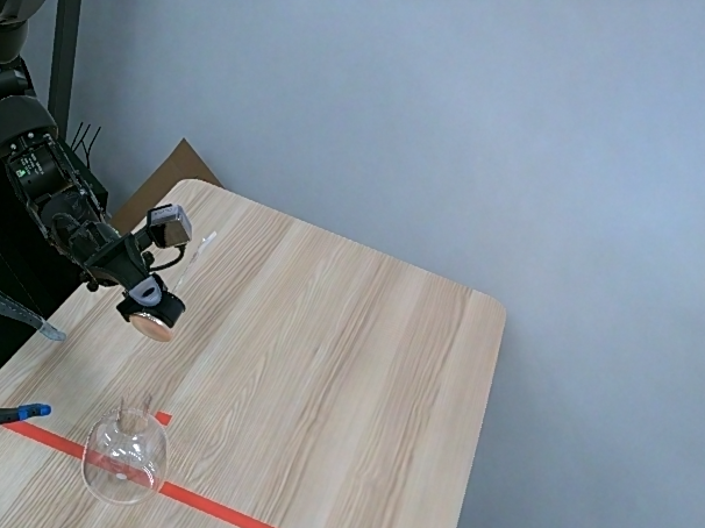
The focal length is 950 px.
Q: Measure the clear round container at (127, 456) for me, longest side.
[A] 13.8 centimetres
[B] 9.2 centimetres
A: [A] 13.8 centimetres
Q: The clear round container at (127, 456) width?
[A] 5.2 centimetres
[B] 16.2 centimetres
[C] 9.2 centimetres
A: [C] 9.2 centimetres
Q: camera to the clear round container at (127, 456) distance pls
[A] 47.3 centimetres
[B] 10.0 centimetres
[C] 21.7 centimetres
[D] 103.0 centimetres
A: [D] 103.0 centimetres
